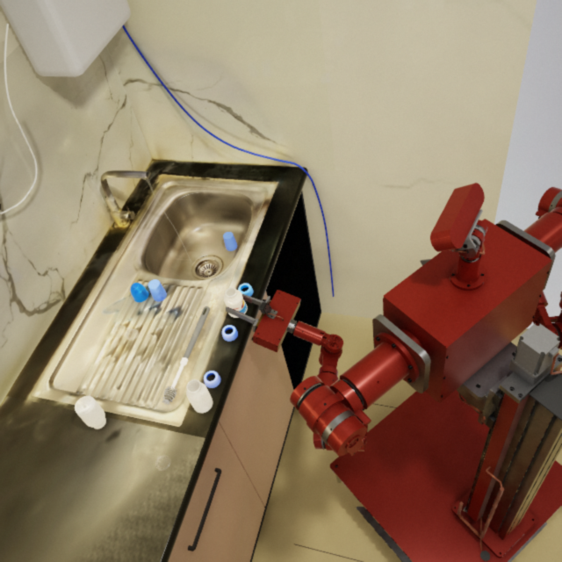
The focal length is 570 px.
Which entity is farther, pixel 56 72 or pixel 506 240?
pixel 56 72

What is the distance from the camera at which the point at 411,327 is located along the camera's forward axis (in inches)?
44.18

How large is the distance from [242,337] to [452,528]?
88.9 centimetres

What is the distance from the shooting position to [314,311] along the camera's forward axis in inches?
104.82

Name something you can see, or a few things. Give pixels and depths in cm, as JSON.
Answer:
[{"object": "metal tap", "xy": [127, 174], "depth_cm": 176.3}, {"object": "bottle brush", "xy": [170, 395], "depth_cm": 149.2}, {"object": "white printed bottle", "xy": [240, 305], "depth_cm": 158.8}, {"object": "frosted bottle", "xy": [85, 406], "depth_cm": 141.9}]

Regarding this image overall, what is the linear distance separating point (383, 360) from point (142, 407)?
0.72m

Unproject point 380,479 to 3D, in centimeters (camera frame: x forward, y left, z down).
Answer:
(187.9, -32.9, 65.6)

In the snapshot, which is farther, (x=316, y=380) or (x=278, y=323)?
(x=278, y=323)

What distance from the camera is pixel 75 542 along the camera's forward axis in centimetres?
130.8

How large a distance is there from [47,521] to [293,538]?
39.40 inches

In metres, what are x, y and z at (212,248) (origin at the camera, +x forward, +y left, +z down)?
(2.091, 0.250, -0.121)

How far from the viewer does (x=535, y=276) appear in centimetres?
113.1

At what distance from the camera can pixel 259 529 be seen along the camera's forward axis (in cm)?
208.3

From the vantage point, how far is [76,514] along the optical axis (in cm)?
134.9

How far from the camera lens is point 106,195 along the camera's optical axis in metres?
1.85

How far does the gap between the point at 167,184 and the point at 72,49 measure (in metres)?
0.68

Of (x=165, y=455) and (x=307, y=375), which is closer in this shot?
(x=165, y=455)

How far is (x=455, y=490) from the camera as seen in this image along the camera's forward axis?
182.3 centimetres
